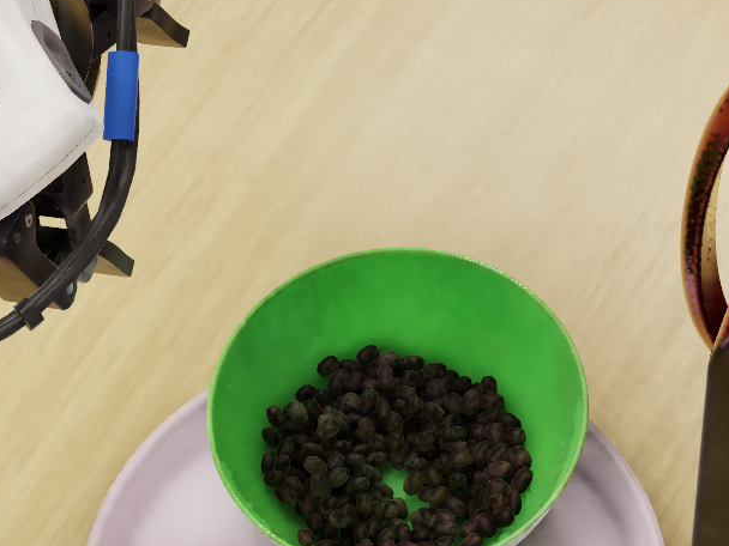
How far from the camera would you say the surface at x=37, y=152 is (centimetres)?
131 cm
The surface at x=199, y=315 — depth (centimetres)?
174 cm
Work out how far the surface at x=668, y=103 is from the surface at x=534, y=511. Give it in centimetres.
25 cm
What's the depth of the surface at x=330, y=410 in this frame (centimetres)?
168 cm
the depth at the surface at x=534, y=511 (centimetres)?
164 cm
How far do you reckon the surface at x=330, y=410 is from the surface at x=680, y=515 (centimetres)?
16 cm
